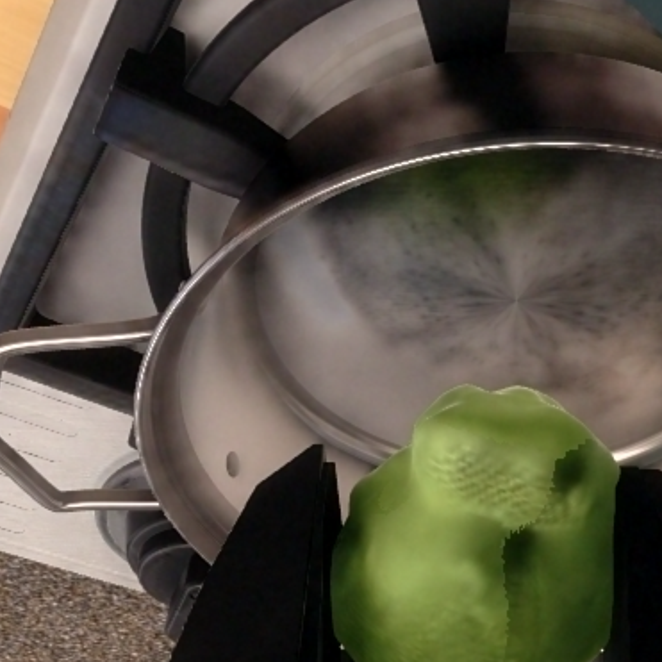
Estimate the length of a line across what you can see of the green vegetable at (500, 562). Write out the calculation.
True span ≈ 3.1 cm
Edges: (332, 553), (613, 568)
Span in the image = √((613 − 332)² + (568 − 553)²) = 281 px
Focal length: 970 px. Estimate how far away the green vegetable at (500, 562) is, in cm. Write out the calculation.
Depth = focal length × true span ÷ span in the image = 970 × 3.1 ÷ 281 = 10.7 cm
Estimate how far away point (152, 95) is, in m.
0.13
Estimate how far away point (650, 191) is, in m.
0.13
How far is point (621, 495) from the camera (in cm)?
10.5
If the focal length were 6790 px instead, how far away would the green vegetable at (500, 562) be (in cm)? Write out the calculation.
Depth = focal length × true span ÷ span in the image = 6790 × 3.1 ÷ 281 = 74.9 cm
